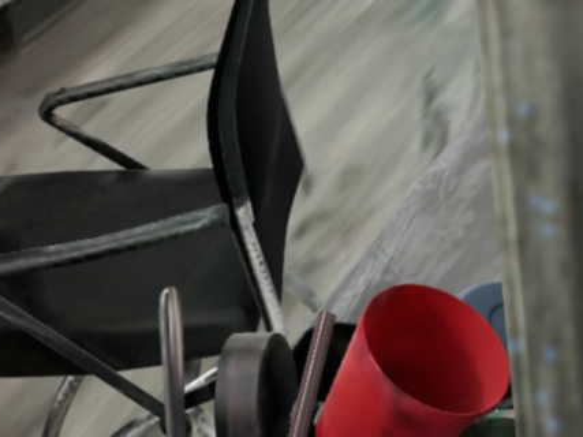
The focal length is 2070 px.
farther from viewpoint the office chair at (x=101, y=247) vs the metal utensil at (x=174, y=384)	office chair
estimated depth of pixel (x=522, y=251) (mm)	561
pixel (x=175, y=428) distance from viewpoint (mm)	1034
